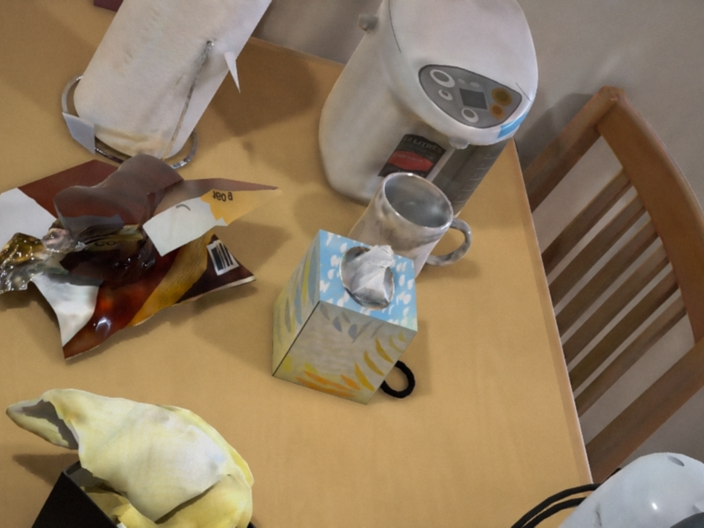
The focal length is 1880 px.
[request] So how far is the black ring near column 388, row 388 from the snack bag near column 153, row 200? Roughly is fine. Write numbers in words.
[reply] thirty-five centimetres
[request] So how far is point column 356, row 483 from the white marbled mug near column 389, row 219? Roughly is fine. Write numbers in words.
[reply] thirty-four centimetres
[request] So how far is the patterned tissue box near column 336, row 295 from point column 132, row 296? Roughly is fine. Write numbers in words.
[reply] twenty-two centimetres
